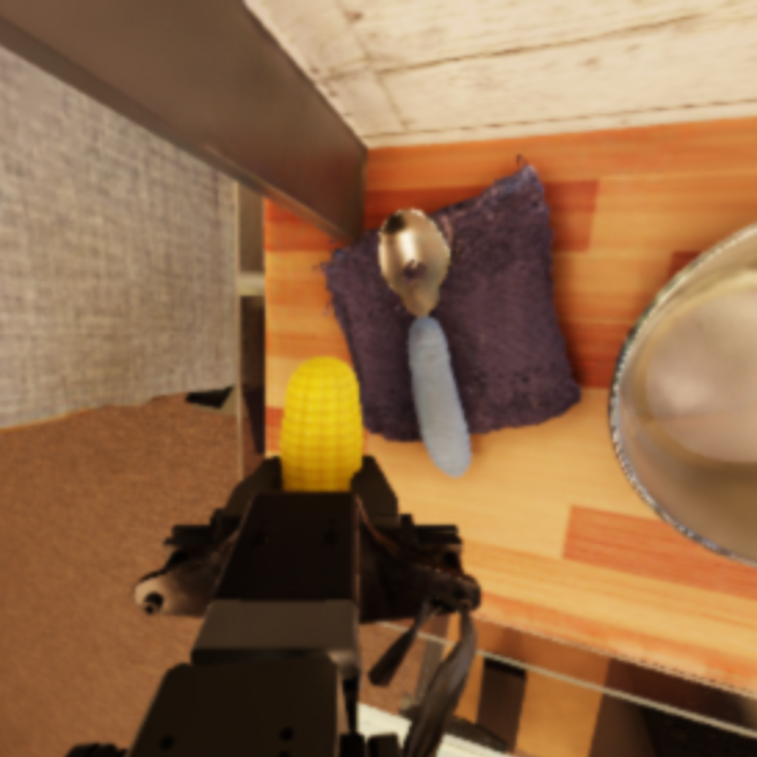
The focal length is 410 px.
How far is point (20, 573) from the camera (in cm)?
131.4
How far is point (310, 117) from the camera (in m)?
0.14
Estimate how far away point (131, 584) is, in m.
1.14
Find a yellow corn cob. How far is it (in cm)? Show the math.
Position in the image: (319, 393)
Opposite edges: (281, 424), (361, 424)
Size in the image = 361 - 281 = 80 px
Physical size ~ 3.0 cm
Depth = focal length * physical size / size in the image = 410 * 3.0 / 80 = 15.4 cm
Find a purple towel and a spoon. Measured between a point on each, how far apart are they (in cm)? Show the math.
Purple towel: at (495, 269), depth ~ 18.2 cm
Spoon: at (454, 437), depth ~ 19.7 cm
Difference across the image ~ 7.7 cm
Depth difference = 19.7 - 18.2 = 1.5 cm
Straight-line distance = sqrt(difference across the image**2 + depth difference**2) = sqrt(7.7**2 + 1.5**2) = 7.8 cm
